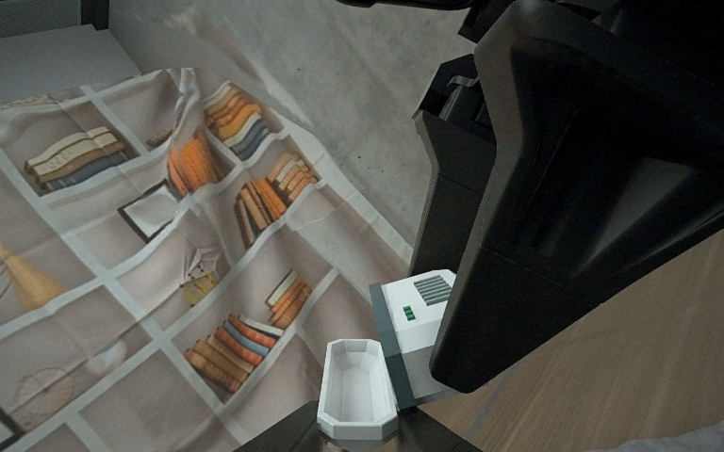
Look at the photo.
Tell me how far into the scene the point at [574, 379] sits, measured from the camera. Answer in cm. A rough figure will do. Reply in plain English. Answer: In camera coordinates, the point at [574, 379] has a depth of 58 cm.
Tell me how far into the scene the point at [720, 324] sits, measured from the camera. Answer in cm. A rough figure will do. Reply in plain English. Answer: In camera coordinates, the point at [720, 324] has a depth of 48 cm.
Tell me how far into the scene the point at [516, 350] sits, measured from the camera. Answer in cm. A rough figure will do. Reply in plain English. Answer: In camera coordinates, the point at [516, 350] has a depth of 10 cm.
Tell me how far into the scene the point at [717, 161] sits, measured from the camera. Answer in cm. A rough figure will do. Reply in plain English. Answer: In camera coordinates, the point at [717, 161] has a depth of 8 cm.
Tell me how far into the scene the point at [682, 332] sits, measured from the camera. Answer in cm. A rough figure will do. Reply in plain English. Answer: In camera coordinates, the point at [682, 332] has a depth of 51 cm.
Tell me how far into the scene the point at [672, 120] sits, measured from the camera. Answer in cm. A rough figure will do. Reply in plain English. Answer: In camera coordinates, the point at [672, 120] has a depth of 7 cm.
